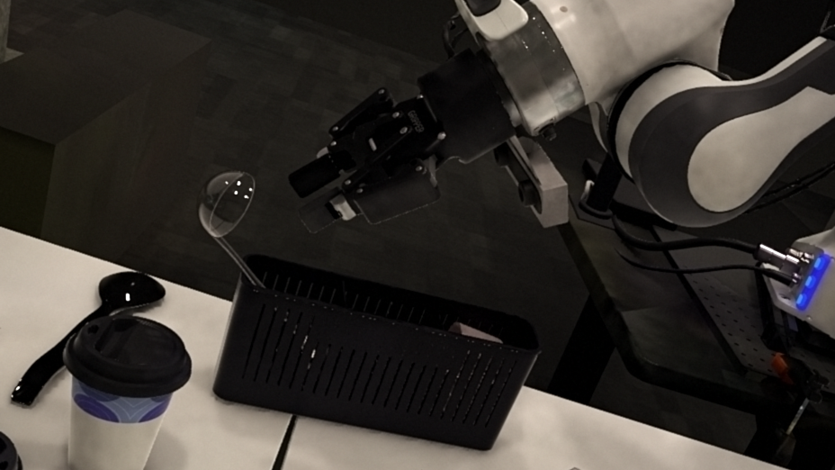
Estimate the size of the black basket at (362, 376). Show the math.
Actual size ≈ 25.3 cm
Edge pixels: (226, 323), (519, 393)
Size in the image = √((519 − 226)² + (393 − 323)²) = 301 px
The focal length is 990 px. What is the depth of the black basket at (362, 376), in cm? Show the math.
Depth = focal length × actual size ÷ size in the image = 990 × 25.3 ÷ 301 = 83.2 cm
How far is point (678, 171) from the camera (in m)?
0.676
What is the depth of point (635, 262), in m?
1.337
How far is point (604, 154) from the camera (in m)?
1.842
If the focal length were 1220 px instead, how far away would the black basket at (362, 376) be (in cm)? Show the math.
Depth = focal length × actual size ÷ size in the image = 1220 × 25.3 ÷ 301 = 102.5 cm
